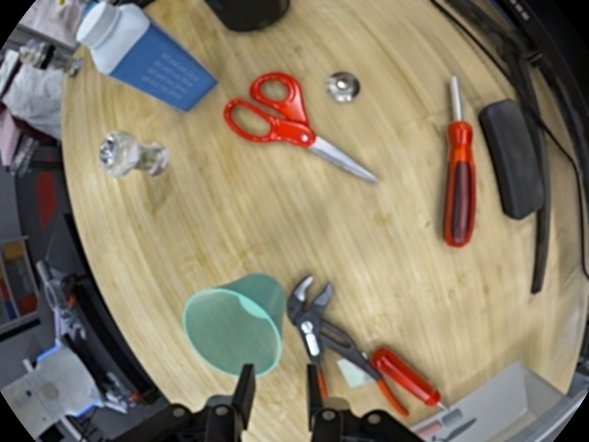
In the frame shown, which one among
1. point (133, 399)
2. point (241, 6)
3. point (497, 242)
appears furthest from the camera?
point (133, 399)

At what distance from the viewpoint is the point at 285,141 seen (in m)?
0.210

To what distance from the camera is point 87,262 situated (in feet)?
1.155

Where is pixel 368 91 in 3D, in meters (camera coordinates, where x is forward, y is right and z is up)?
(0.191, 0.070, 0.123)

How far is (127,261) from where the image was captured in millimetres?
264

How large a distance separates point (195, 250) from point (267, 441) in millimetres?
337

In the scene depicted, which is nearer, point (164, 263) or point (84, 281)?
point (164, 263)

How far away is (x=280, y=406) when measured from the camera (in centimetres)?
24.5

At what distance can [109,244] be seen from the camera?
0.269m

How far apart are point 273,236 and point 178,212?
11.3 cm

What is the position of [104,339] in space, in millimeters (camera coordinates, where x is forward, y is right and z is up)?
(316, -379, -236)

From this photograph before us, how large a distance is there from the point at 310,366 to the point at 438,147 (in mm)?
209

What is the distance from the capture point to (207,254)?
9.32 inches

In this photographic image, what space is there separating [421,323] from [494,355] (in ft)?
0.471

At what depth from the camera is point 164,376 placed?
28.1 cm

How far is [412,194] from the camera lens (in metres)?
0.195

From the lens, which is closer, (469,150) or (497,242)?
(469,150)
